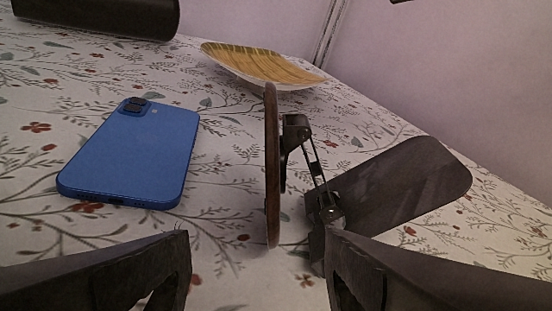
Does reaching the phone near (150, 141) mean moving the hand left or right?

left

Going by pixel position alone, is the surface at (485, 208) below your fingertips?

no

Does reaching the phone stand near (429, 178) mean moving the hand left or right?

right

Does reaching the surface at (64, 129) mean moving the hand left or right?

left

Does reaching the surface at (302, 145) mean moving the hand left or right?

right

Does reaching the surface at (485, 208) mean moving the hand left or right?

right

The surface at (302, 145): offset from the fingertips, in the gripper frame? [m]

right by 0.020 metres, up by 0.016 metres, forward by 0.082 metres

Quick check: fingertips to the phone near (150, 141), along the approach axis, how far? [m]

0.152 metres

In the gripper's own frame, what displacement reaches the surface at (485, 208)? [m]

right by 0.236 metres, down by 0.087 metres, forward by 0.230 metres

